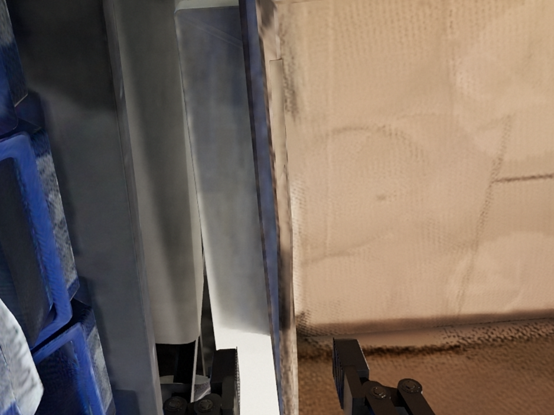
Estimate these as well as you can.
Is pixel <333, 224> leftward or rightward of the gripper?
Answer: Right.
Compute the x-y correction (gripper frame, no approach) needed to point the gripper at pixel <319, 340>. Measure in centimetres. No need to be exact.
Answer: Right 4cm and down 11cm.
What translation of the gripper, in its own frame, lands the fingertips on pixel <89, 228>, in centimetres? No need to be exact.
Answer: Left 12cm, down 2cm and forward 16cm.
